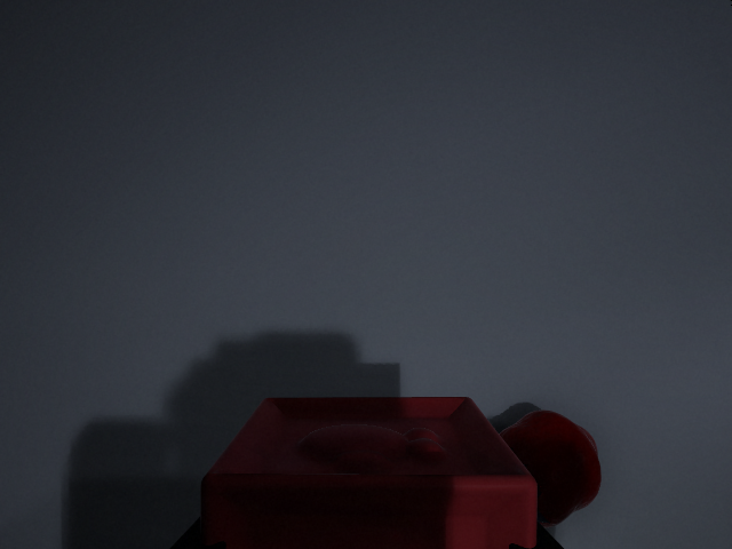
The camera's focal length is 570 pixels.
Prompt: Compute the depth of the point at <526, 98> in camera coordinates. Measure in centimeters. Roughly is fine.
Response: 32 cm

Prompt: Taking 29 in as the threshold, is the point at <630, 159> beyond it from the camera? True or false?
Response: false

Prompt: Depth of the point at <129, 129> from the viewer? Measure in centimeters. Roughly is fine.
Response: 32 cm

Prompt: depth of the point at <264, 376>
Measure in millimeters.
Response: 270 mm

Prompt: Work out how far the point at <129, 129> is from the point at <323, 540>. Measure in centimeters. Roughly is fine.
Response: 28 cm

